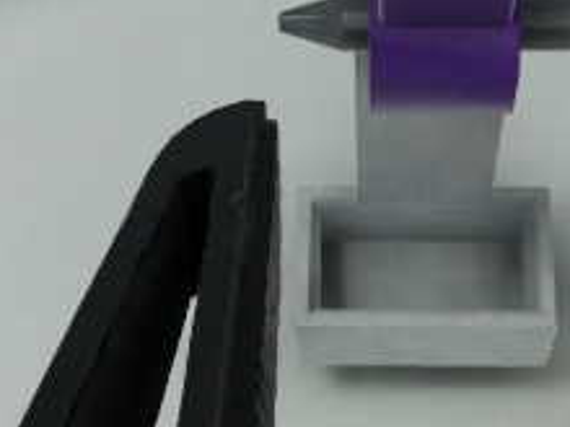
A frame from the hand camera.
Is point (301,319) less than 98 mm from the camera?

no

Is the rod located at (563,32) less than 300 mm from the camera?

yes

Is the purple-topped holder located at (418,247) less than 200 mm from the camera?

no

